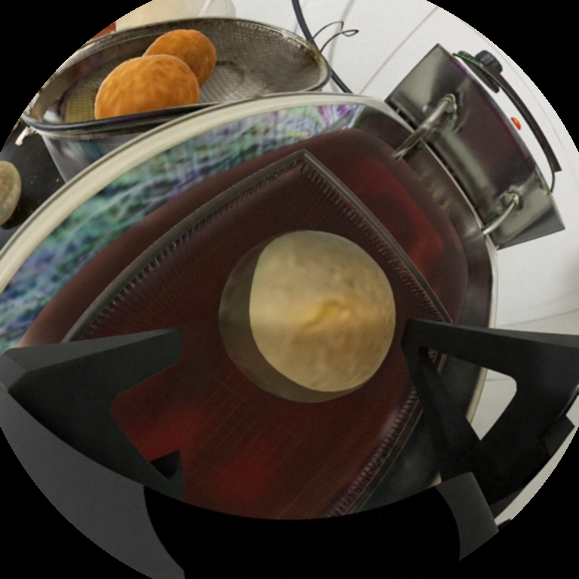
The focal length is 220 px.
Question: From the jaws, how far left or right is the steel mesh strainer at pixel (250, 59)? Answer in a sentence.
Answer: I need to move sideways to line up with the steel mesh strainer at pixel (250, 59), and the move is 52 mm left.

Question: The spot at (258, 59) within 120 mm of the fingers' ends? (Y/N)
Answer: N

Question: am i left of the spot at (454, 214)
(Y/N)
Answer: Y

Question: Measure how far the spot at (304, 110) is from the gripper's fingertips. Reply in plain English.
Answer: Straight-line range from the fingertips to the spot at (304, 110): 104 mm.

Question: Tell me whether the steel mesh strainer at pixel (250, 59) is above or below the gripper axis in the wrist view, and how far. Answer in a sentence.
Answer: Seen from the wrist camera, the steel mesh strainer at pixel (250, 59) sits off the gripper axis vertically, at 235 mm up.

